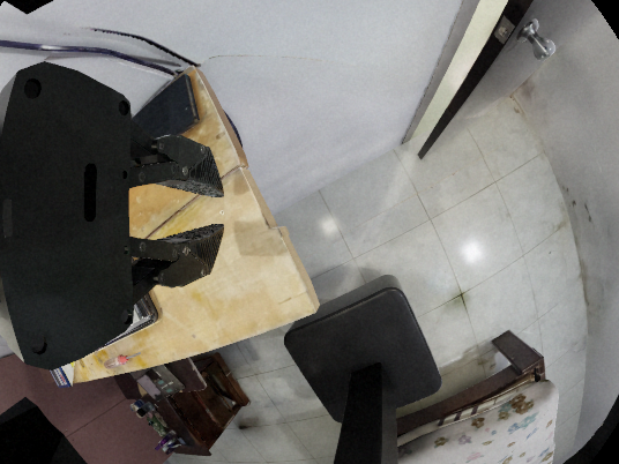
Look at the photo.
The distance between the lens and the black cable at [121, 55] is 5.9 inches.
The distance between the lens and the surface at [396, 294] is 37.6 inches.
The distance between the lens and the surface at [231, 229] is 8.4 inches.
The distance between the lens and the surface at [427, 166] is 47.3 inches.
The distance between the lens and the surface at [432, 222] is 47.7 inches.
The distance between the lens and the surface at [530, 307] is 43.0 inches.
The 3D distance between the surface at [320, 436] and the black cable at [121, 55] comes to 80.9 inches.
